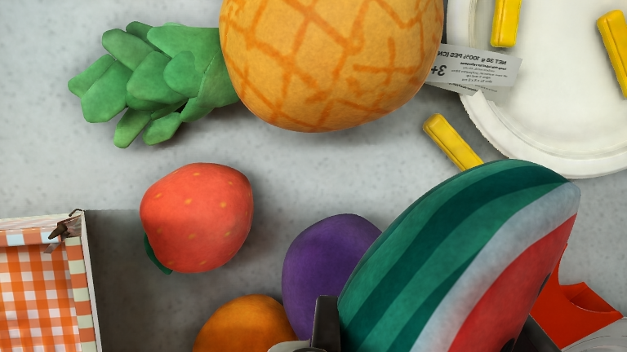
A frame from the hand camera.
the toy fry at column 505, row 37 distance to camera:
27.6 centimeters
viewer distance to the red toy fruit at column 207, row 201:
23.6 centimeters
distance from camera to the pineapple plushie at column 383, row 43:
19.5 centimeters
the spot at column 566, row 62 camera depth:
29.6 centimeters
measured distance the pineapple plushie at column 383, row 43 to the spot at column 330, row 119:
4.0 centimeters
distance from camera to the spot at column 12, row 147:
25.7 centimeters
